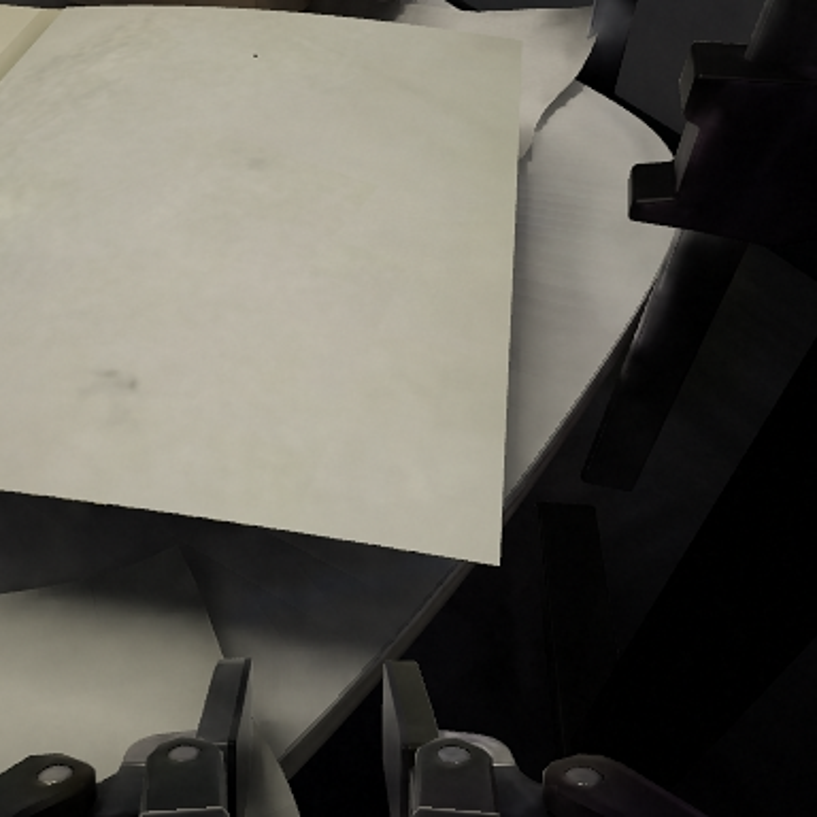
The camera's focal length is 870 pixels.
Is point (496, 84) on the gripper's right or left side? Use a full sentence.
=> With the gripper as reference, point (496, 84) sits to the right.
Determine how far the end effector tips are from point (135, 237). Report lengths in mm. Use a full sentence.
=> The gap between the jaw tips and point (135, 237) is about 130 millimetres.
Along the tool's pointing axis, how far past the tip is point (496, 84)? Report lengths in mm. Use a full sentence.
=> The along-axis distance from the fingertips to point (496, 84) works out to 141 millimetres.
